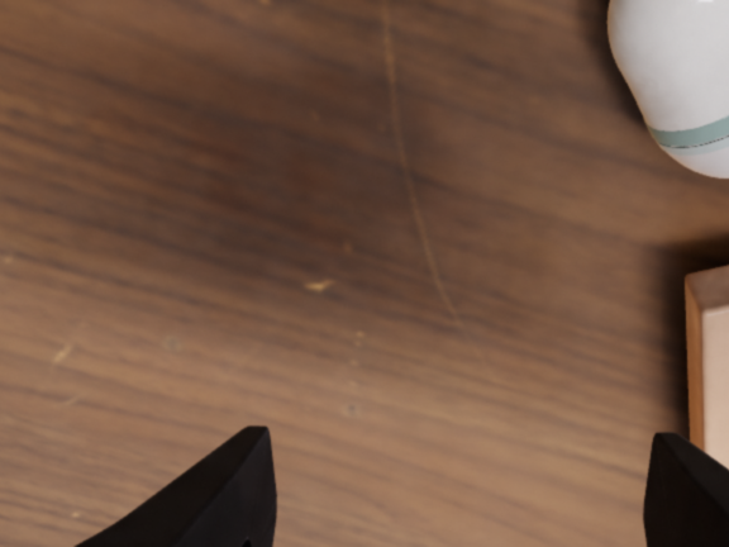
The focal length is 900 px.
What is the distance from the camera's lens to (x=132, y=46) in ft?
0.554

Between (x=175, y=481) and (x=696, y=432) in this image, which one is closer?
(x=175, y=481)

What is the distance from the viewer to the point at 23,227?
0.642ft

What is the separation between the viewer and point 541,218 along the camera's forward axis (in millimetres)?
183

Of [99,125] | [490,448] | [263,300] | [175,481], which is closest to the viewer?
[175,481]

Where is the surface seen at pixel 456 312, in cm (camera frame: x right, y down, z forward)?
(2.0, 0.9, 19.9)

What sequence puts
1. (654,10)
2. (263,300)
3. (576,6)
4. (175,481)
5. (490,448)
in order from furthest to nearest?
(490,448) > (263,300) > (576,6) > (654,10) > (175,481)

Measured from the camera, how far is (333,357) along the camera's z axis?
0.210 meters

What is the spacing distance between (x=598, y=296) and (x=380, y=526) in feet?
0.307

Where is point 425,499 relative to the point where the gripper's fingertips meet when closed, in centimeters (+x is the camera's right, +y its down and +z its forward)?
(0.4, 3.4, 11.9)

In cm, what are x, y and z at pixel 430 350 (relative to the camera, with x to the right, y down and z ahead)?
(1.5, 1.8, 20.6)

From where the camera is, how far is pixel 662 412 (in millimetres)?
211

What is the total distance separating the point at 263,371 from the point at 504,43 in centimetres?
9.7

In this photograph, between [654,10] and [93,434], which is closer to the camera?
[654,10]

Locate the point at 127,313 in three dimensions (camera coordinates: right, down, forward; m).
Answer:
(-0.054, 0.009, 0.207)

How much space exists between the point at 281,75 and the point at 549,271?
0.069 metres

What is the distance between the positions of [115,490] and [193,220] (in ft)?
0.306

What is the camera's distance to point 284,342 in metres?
0.208

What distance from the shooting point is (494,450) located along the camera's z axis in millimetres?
223

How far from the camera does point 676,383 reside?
0.205 metres

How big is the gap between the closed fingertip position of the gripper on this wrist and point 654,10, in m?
0.075

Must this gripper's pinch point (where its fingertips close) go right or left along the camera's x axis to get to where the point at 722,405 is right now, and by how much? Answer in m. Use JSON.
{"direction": "right", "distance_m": 0.059}

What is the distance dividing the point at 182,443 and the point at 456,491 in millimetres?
71

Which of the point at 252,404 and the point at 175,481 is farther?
the point at 252,404

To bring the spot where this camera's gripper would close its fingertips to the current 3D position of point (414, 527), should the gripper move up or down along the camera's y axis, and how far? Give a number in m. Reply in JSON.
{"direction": "down", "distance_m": 0.043}

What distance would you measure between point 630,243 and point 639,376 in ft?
0.122

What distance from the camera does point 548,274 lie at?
0.625 ft
